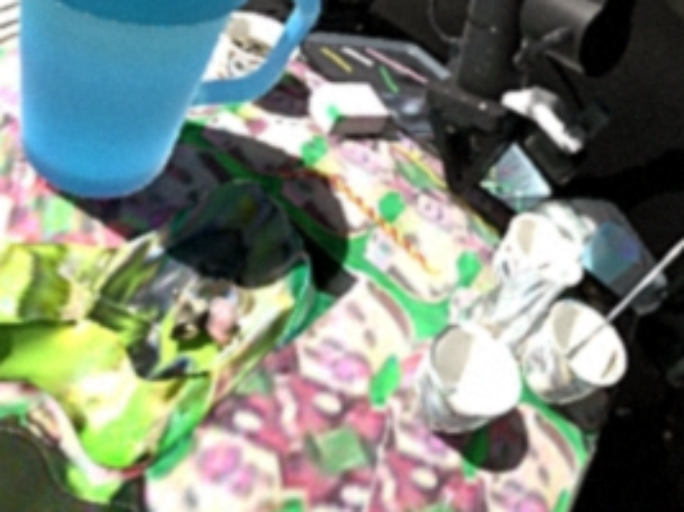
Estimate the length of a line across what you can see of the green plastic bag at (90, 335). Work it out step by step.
True size ~ 13.7 cm
Opposite edges: (66, 243), (126, 468)
Size in pixels = sqrt((126 - 66)**2 + (468 - 243)**2) = 233 px
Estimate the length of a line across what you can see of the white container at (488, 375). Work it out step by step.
True size ~ 6.6 cm
Opposite edges: (440, 330), (483, 424)
Size in pixels = sqrt((483 - 440)**2 + (424 - 330)**2) = 103 px
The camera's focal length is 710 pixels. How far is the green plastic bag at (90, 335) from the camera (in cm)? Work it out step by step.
Distance from the camera = focal length * true size / size in pixels = 710 * 13.7 / 233 = 41.7 cm
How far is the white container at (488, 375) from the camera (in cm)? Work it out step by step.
Distance from the camera = focal length * true size / size in pixels = 710 * 6.6 / 103 = 45.5 cm
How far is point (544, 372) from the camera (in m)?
0.48
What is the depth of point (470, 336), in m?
0.46
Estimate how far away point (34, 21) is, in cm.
35.2
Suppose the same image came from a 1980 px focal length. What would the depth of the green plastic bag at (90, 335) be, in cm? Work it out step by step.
Distance from the camera = focal length * true size / size in pixels = 1980 * 13.7 / 233 = 116.4 cm
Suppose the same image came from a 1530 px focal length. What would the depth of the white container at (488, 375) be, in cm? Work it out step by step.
Distance from the camera = focal length * true size / size in pixels = 1530 * 6.6 / 103 = 98.0 cm
